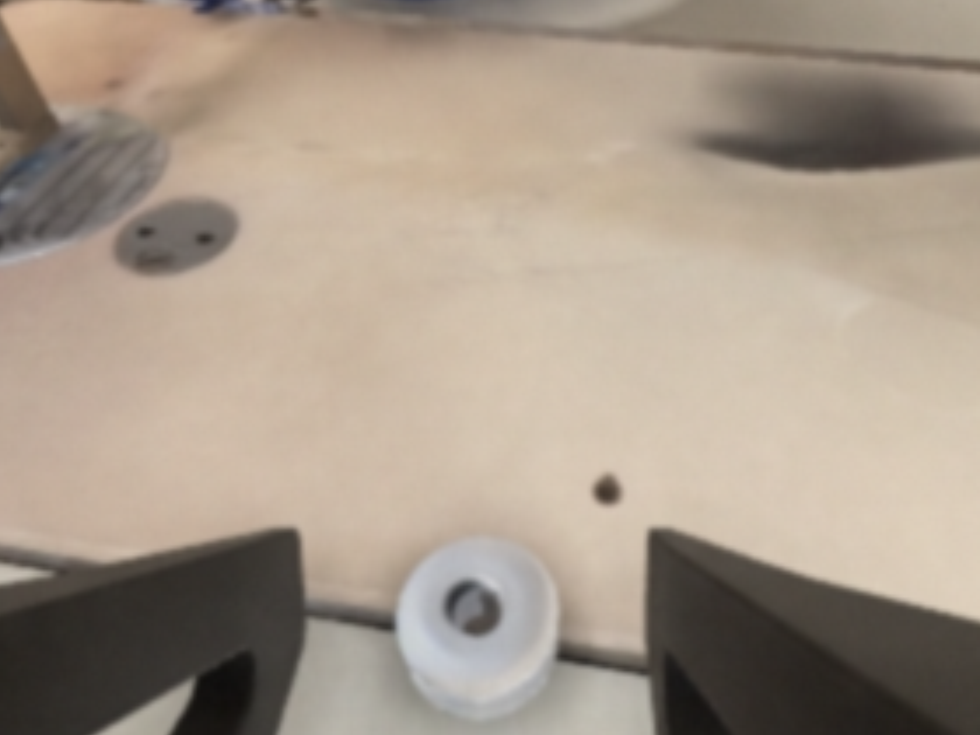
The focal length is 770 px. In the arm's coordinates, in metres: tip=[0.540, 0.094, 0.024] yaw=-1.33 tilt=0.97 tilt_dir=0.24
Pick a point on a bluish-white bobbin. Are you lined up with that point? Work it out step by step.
Bluish-white bobbin: pixel (526, 635)
Going straight down, the gripper lands at: (486, 649)
Gap right in the image ≈ 0.006 m
Gap up in the image ≈ -0.001 m
Image right, in the arm's axes = (cos(yaw), sin(yaw)) = (cos(-1.33), sin(-1.33)) = (0.238, -0.971)
Image up, in the arm's axes = (-sin(yaw), cos(yaw)) = (0.971, 0.238)
Move = gap right · image right + gap up · image up = 0.006 · (0.238, -0.971) + (-0.001) · (0.971, 0.238) = (0.000, -0.006) m
Target = tip + move = (0.540, 0.094) + (0.000, -0.006) = (0.540, 0.088) m
Length of the move = √(0.000² + (-0.006)²) = 0.006 m
Lined up (within 0.02 m)? 0.006 < 0.02, so yes
